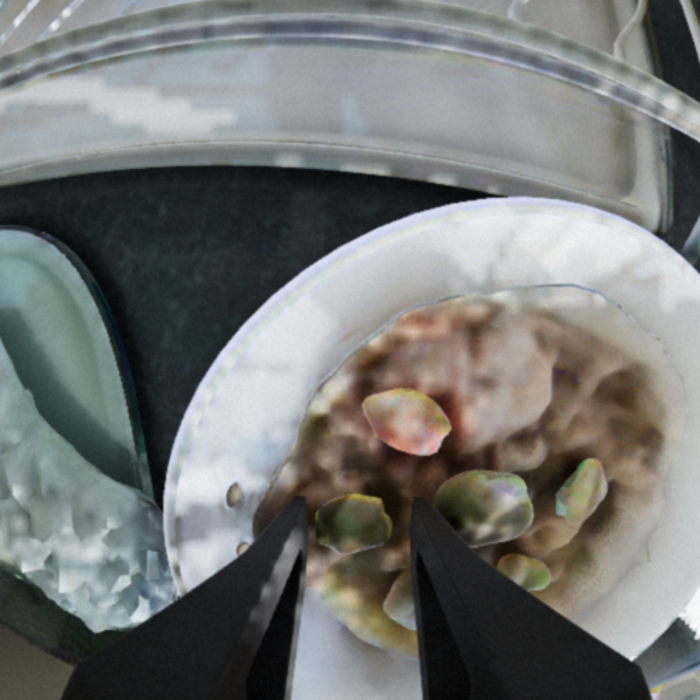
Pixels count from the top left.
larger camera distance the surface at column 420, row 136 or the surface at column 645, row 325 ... The surface at column 420, row 136
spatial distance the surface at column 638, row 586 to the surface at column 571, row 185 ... 5.4 inches
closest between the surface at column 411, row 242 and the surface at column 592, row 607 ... The surface at column 411, row 242
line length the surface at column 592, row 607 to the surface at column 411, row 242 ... 5.3 inches
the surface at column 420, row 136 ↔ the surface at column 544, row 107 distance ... 1.9 inches
